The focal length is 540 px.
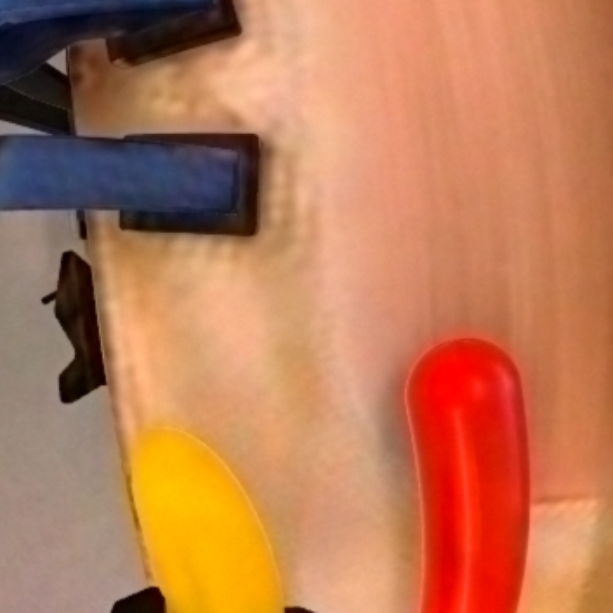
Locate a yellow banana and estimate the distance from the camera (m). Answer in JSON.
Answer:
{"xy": [204, 527], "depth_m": 0.100}

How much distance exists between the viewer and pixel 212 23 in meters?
0.12

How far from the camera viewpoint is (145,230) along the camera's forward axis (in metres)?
0.12

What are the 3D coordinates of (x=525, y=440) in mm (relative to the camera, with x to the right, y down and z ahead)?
(50, 28, 111)

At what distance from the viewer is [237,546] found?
0.10m

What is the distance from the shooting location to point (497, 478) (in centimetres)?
10.6

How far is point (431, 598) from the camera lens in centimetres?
11.6

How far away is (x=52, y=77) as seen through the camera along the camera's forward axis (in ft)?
0.46

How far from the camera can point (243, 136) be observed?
0.392 ft

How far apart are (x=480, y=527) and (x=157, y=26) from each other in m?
0.14

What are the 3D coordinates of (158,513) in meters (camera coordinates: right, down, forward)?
(-0.030, 0.043, 0.102)

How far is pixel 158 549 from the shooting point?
0.333 ft
